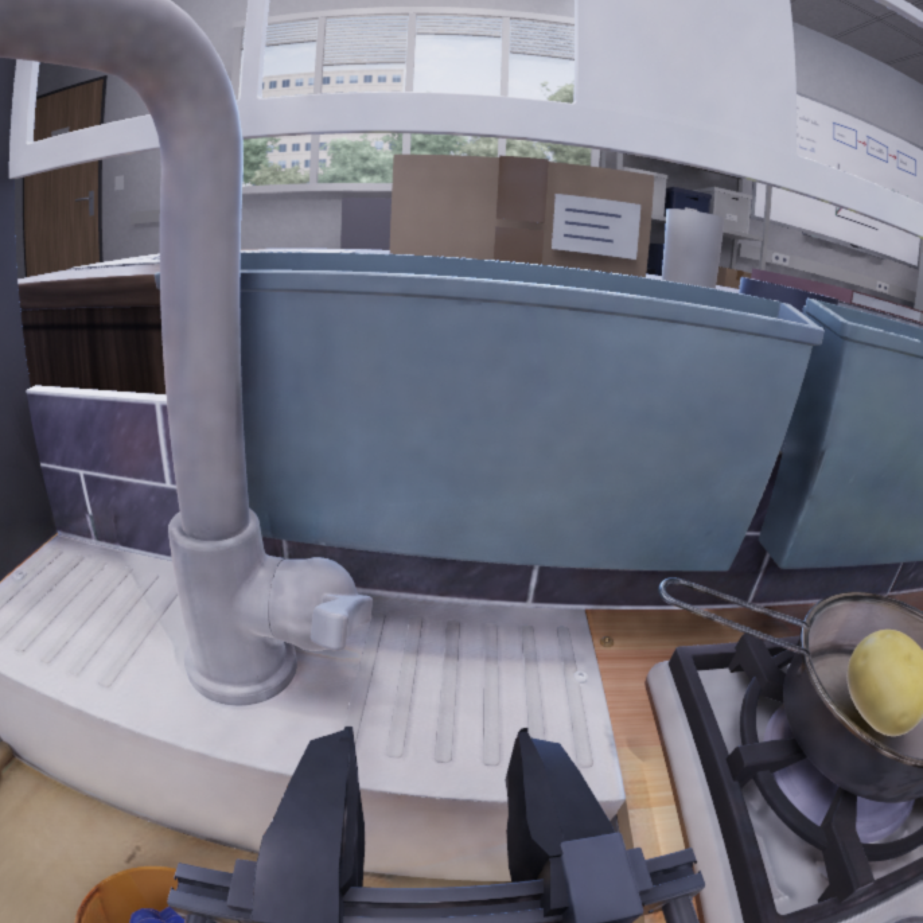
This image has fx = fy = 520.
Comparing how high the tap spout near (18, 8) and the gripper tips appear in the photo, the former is higher.
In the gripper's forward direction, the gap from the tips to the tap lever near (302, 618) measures 7 cm.
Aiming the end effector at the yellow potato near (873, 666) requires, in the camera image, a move down.
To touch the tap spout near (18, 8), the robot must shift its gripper 8 cm to the left, 16 cm up and 1 cm forward.
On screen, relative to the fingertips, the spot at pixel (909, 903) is lower.
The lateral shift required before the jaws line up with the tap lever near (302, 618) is 4 cm to the left.
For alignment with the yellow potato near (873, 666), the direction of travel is right.
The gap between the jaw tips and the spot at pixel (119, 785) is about 20 cm.
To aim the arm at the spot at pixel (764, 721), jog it 14 cm to the right and 6 cm down.
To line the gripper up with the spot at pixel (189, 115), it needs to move 7 cm to the left.
